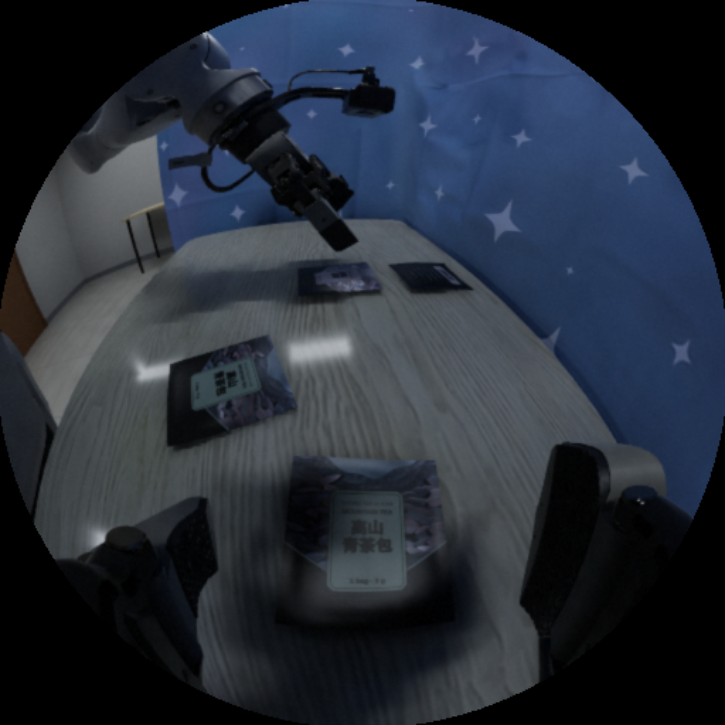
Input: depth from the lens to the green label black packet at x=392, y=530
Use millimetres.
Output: 101 mm or so.
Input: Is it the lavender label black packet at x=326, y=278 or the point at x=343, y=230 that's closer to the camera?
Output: That's the point at x=343, y=230.
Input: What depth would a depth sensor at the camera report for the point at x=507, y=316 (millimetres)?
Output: It's roughly 254 mm from the lens.
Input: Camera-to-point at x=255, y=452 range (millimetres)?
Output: Around 130 mm.
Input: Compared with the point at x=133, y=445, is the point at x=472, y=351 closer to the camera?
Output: no
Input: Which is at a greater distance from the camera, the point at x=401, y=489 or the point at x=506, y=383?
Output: The point at x=506, y=383 is further.
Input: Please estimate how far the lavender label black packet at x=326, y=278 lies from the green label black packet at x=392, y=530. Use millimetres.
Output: They're about 250 mm apart.
